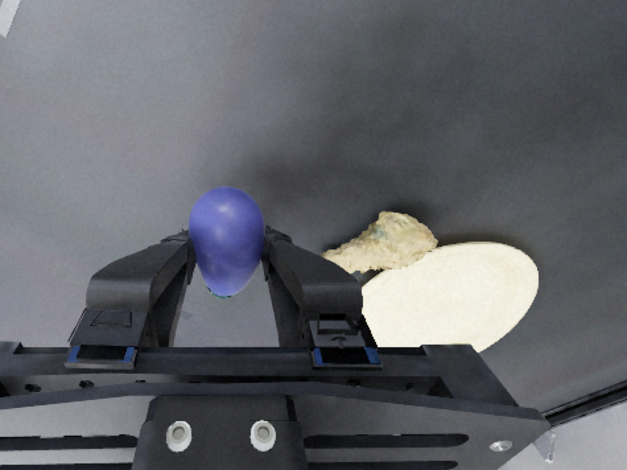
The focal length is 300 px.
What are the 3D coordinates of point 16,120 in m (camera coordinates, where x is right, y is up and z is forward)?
(-0.185, 0.072, 0.146)

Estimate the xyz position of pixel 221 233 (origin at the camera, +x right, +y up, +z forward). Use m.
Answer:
(-0.043, 0.001, 0.128)

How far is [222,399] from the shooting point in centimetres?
5.5

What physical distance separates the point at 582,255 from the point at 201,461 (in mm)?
384

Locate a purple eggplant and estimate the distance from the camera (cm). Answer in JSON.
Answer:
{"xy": [222, 250], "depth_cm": 13.1}

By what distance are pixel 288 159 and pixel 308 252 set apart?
10.4cm

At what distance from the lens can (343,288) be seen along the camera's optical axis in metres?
0.101

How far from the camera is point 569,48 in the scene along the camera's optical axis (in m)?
0.224

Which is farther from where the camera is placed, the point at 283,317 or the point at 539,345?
the point at 539,345

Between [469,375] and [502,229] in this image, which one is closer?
[469,375]

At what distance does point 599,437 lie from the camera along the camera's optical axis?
0.534 meters

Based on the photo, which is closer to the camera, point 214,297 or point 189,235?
point 189,235

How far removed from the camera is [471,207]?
11.00 inches

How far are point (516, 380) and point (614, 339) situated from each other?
0.107 m

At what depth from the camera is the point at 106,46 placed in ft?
0.471

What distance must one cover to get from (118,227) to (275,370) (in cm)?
19.1

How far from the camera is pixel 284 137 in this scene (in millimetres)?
203

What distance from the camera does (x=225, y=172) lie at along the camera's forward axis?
0.204 m

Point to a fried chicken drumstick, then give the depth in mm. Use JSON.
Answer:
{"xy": [394, 244], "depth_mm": 239}
